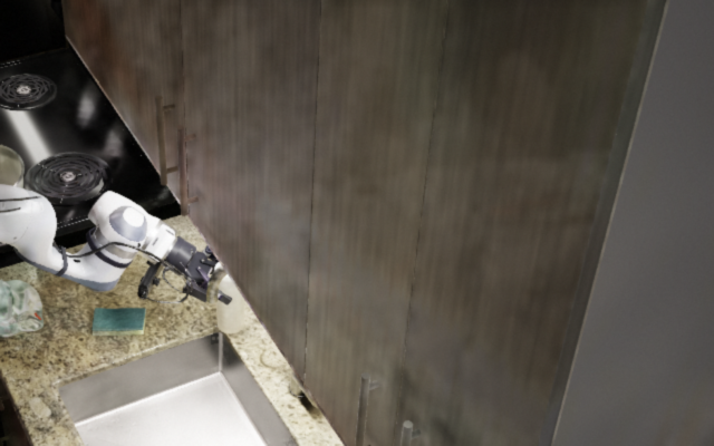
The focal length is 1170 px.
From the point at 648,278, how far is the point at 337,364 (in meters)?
0.615

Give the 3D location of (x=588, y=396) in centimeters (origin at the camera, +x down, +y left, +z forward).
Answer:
(17.4, -23.2, 116.9)

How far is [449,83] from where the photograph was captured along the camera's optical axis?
1135 millimetres

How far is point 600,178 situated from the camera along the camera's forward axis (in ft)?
3.164

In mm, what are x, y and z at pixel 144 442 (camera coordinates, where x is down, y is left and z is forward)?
(486, 471, 2588)

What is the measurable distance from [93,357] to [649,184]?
1799mm

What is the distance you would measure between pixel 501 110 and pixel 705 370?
1.364 feet

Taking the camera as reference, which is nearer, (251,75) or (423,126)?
(423,126)

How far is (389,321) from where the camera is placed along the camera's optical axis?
1.415 m

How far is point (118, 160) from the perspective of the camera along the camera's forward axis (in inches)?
118.82

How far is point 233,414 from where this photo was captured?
2661 millimetres

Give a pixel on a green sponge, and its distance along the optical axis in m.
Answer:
[103, 322], 2.615 m

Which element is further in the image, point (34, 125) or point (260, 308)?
point (34, 125)

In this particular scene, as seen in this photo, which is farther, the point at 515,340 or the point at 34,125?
the point at 34,125

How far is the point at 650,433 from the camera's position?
129.6cm

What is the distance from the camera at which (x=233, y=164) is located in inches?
69.07

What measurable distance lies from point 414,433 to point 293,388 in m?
1.097

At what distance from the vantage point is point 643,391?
1225 millimetres

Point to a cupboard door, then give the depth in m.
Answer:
(370, 246), 1.403 m
